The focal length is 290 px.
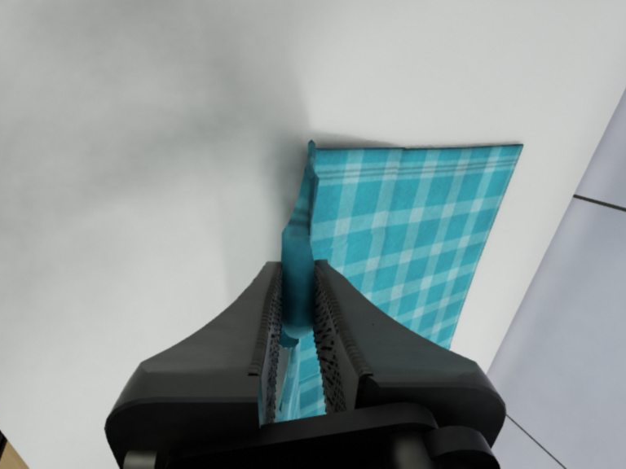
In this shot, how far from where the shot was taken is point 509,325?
52.8 centimetres

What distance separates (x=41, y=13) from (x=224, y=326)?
0.146 m

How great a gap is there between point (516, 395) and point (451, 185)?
48.0cm

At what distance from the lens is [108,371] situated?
0.187 m

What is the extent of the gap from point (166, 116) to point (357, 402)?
153 mm

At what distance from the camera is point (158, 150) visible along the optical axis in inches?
5.78

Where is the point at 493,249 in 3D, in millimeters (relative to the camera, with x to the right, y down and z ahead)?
(210, 18, 368)

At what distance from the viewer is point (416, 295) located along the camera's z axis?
322mm

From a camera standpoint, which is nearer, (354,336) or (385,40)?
(354,336)

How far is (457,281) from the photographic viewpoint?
0.350 meters

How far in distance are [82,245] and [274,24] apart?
156 millimetres

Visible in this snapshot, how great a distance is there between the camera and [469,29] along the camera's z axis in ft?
0.698

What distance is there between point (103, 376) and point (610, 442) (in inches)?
24.79

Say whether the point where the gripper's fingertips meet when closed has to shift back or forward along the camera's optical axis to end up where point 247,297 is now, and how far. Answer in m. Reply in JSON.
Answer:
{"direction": "back", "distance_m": 0.038}

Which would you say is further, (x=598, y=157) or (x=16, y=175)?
(x=598, y=157)

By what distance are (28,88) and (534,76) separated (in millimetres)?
351

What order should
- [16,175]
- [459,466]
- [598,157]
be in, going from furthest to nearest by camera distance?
[598,157]
[16,175]
[459,466]

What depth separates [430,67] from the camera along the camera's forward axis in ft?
0.691

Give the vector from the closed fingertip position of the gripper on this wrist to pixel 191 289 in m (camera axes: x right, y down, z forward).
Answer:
(-0.076, 0.018, 0.074)

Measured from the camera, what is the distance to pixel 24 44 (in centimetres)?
10.7

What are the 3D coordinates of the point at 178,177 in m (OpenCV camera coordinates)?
(-0.077, -0.032, 0.157)

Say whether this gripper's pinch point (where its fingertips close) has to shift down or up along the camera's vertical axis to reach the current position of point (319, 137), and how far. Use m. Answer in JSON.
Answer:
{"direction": "up", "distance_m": 0.083}

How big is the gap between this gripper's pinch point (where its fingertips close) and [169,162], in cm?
9.9

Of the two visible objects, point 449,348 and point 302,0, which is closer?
point 302,0

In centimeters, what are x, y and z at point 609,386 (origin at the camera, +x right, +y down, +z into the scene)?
(39.0, 20.3, 42.8)

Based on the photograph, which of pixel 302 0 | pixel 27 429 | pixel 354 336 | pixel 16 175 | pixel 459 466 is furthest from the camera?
pixel 27 429

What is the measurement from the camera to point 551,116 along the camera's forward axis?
0.306 m
